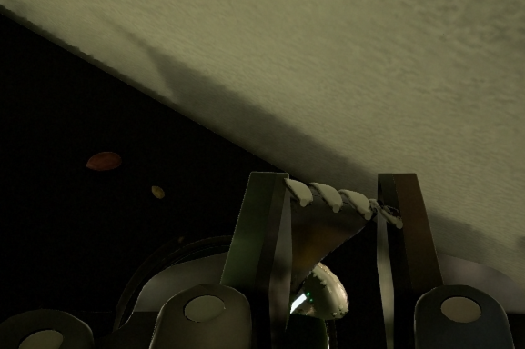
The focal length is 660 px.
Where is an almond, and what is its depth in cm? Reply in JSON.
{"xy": [111, 160], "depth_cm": 37.1}
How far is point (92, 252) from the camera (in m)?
0.366
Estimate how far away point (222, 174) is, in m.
0.387
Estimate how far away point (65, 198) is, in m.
0.370
